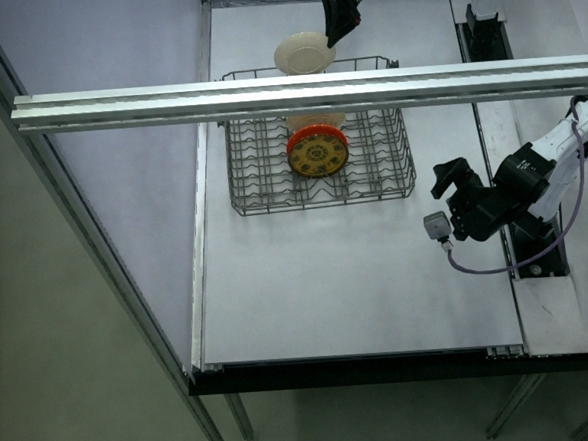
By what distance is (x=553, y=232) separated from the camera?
5.809 ft

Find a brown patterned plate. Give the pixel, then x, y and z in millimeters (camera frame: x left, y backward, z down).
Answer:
(302, 157), at (-22, -1752, -156)

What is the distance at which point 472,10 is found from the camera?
1.854m

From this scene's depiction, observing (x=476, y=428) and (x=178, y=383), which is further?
(x=476, y=428)

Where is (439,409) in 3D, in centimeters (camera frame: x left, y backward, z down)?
(-46.2, -224.2, 59.7)

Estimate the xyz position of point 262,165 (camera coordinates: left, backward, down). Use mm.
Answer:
(80, -1818, -140)

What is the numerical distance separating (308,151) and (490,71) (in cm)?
103.4

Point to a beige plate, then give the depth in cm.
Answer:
(296, 58), 171.5 cm

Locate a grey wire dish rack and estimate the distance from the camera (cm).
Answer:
[226,125], 178.0 cm

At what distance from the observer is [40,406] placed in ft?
7.591

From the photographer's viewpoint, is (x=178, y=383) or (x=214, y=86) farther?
(x=178, y=383)

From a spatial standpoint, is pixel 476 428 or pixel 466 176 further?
pixel 476 428

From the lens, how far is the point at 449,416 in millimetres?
2229

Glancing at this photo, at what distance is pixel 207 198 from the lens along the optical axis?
5.941 ft

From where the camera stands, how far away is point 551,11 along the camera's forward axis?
6.708 feet

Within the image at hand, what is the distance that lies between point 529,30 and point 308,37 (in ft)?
2.392

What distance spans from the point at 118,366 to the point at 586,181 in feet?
5.126

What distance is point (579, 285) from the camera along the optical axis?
5.273 ft

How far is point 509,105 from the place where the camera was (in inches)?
74.23

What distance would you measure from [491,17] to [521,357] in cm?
86.9
